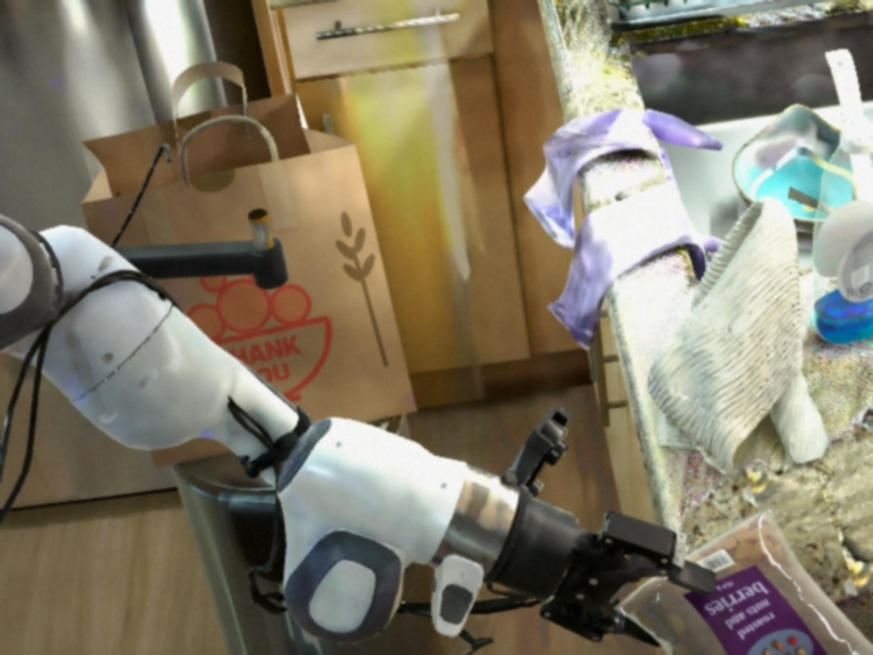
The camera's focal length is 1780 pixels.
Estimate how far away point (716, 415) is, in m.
1.57
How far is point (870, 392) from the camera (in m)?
1.67
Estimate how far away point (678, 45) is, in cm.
224.2
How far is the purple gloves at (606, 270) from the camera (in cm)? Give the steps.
Real span ≈ 18.6 cm
Endpoints: (547, 306), (690, 219)
Apparent span = √((690 − 547)² + (306 − 219)²) = 167 px
Distance = focal length × real span / apparent span = 1780 × 18.6 / 167 = 198.3 cm
